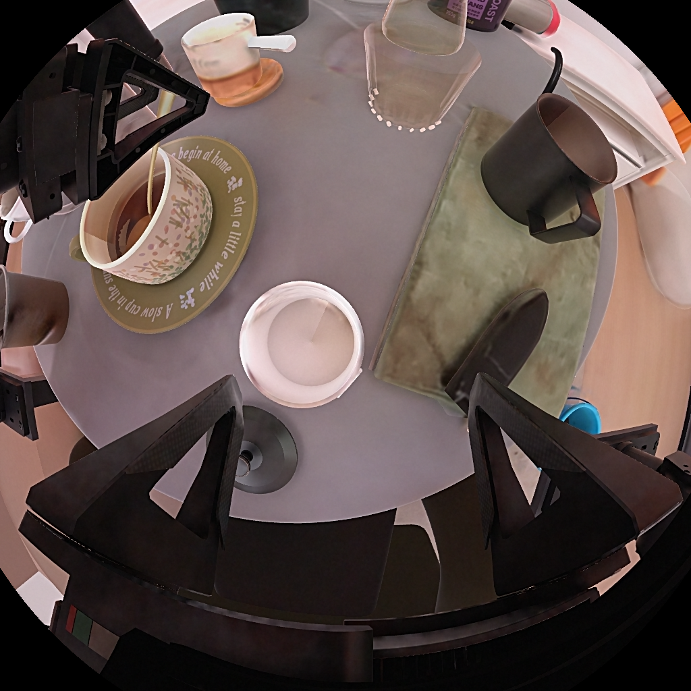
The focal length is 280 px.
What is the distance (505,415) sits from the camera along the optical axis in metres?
0.072

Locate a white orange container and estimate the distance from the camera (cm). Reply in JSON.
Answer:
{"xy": [233, 56], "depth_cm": 12.7}

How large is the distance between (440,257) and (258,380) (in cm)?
14.4

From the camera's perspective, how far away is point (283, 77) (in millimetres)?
181

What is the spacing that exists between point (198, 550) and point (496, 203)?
265mm

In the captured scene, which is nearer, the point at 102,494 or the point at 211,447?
the point at 102,494

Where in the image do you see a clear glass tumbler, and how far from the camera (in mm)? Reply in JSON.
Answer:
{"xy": [404, 52], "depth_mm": 145}

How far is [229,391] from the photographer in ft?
0.306

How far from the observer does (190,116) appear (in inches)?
3.94

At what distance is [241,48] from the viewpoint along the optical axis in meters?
0.122

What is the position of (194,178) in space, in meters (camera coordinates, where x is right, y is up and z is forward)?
(-0.103, 0.115, 0.152)

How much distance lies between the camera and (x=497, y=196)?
0.565ft

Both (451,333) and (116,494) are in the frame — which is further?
(451,333)

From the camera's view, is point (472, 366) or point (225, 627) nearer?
point (225, 627)

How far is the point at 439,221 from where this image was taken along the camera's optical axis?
18.3cm

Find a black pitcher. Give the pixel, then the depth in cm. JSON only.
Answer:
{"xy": [548, 167], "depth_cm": 11.6}

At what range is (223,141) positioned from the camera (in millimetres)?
167

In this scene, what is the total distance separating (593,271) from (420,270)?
17.8cm

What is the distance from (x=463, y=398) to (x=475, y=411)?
0.266 ft

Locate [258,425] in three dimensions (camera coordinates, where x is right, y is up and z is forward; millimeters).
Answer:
(-62, -57, 189)
